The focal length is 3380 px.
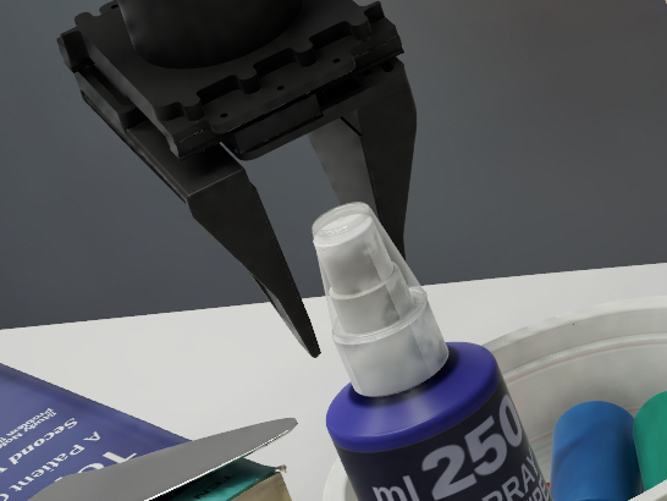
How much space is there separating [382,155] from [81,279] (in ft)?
6.291

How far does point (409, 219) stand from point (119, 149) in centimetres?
27.3

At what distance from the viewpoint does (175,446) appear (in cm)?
117.6

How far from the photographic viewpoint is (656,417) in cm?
107.9

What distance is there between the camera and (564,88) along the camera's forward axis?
2.635 metres

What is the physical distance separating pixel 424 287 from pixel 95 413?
17.3cm

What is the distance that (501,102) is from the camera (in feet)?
8.758

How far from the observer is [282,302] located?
1.082 metres

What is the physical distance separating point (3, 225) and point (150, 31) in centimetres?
193.8

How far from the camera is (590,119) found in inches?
103.89

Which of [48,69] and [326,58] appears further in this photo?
[48,69]

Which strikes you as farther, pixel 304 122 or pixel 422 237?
pixel 422 237

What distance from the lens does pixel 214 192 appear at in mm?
1053

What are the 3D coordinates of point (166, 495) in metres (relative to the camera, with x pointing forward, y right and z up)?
(1.157, -0.057, -0.084)

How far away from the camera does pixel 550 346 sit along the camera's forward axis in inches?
44.34

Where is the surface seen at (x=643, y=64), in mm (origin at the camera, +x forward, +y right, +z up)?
(2590, 238, 143)

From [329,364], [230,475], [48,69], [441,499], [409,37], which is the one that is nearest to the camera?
[441,499]
